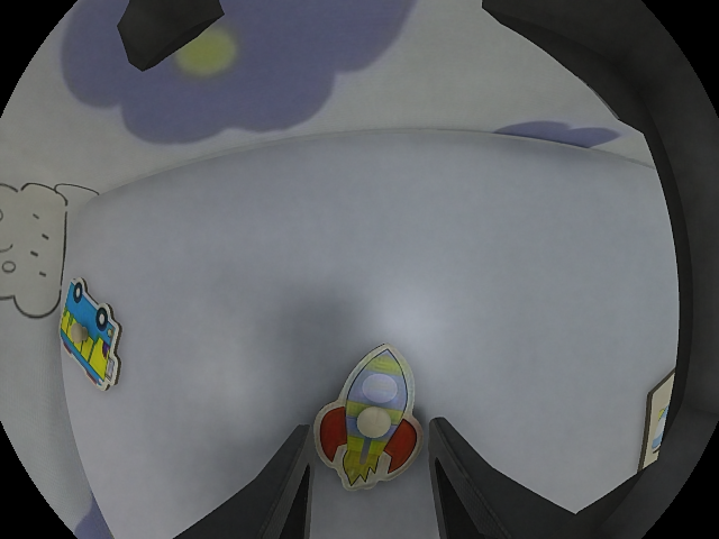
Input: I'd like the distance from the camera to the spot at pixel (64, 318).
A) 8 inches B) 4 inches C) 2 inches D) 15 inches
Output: B)
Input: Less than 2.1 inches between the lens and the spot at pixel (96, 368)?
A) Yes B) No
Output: B)
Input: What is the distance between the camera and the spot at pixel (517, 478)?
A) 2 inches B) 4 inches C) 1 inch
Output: B)
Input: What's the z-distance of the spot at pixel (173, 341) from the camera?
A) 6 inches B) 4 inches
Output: B)
